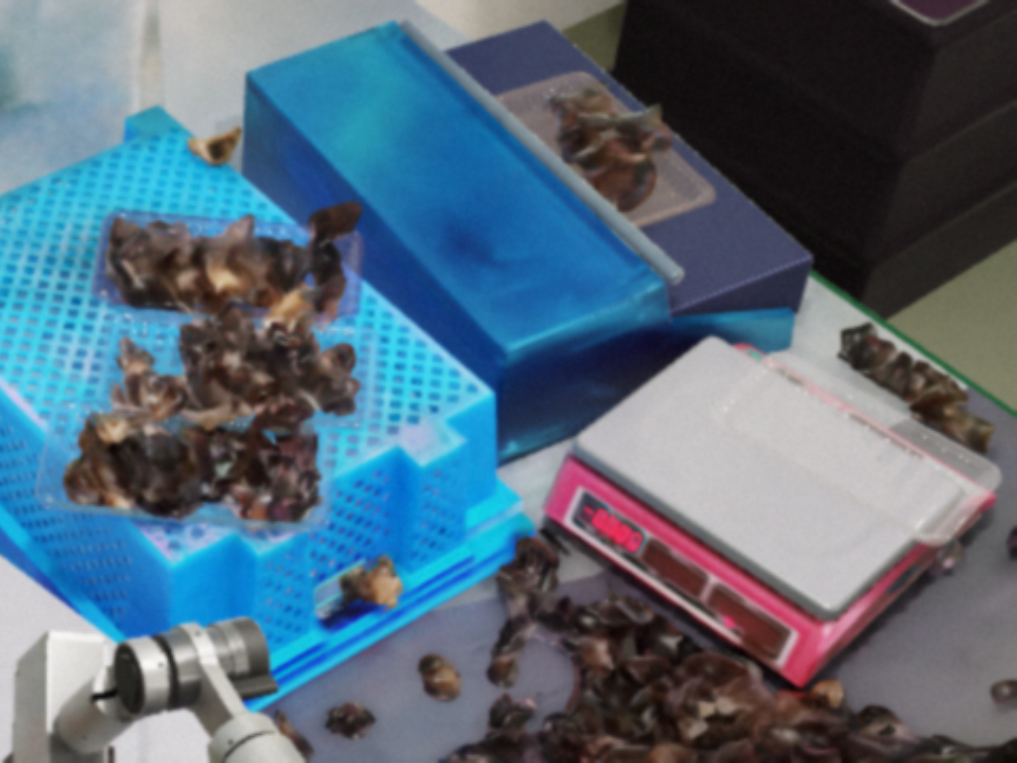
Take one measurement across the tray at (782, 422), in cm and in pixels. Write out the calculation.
Actual span ≈ 25.0 cm
Edge pixels: (739, 379), (973, 512)
Apparent span = √((973 - 739)² + (512 - 379)²) = 269 px
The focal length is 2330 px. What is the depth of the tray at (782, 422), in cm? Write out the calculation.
Depth = focal length × actual span / apparent span = 2330 × 25.0 / 269 = 216.5 cm
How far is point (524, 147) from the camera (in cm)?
236.0
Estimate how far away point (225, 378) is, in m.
2.051
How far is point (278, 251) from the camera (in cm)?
218.2
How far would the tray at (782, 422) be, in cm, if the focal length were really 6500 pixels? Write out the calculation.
Depth = focal length × actual span / apparent span = 6500 × 25.0 / 269 = 604.1 cm
